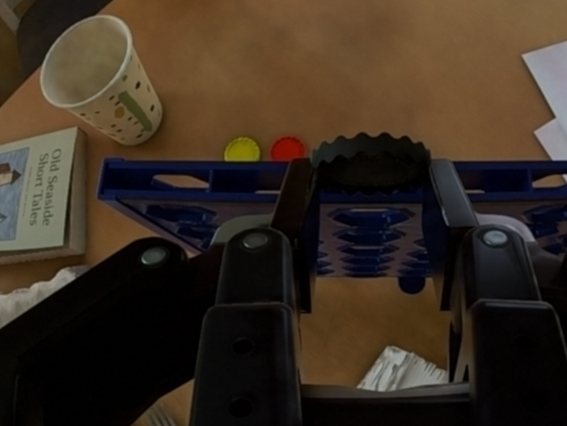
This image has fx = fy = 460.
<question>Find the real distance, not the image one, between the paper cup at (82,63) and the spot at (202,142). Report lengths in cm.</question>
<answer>13.7 centimeters</answer>
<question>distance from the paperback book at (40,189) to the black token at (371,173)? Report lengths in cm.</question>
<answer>38.8 centimeters</answer>
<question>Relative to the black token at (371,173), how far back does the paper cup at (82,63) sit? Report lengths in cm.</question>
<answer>26.9 centimeters</answer>
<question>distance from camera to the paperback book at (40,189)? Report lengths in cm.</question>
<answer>40.9 centimeters</answer>
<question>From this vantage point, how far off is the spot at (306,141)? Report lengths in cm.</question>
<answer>41.3 centimeters</answer>
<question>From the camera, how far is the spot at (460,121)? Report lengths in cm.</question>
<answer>39.5 centimeters</answer>
